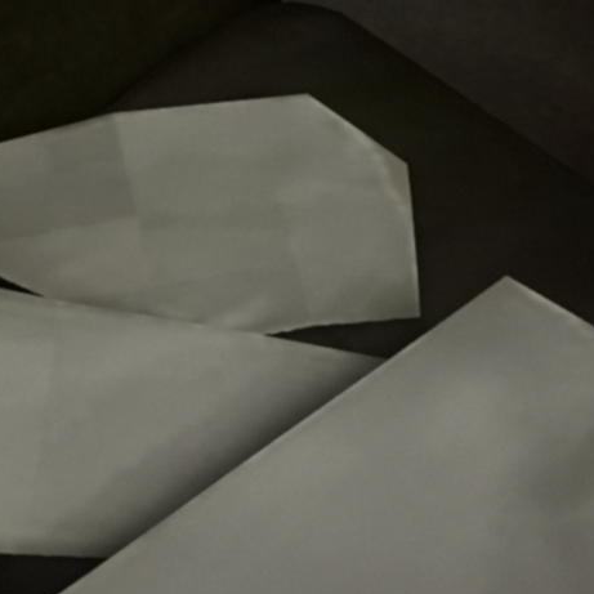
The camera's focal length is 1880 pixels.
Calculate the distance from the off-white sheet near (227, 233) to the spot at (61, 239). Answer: Roughly 76mm
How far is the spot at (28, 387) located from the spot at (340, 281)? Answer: Roughly 149mm
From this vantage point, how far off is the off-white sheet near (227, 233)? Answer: Roughly 865mm
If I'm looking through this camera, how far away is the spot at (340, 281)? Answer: Roughly 853mm
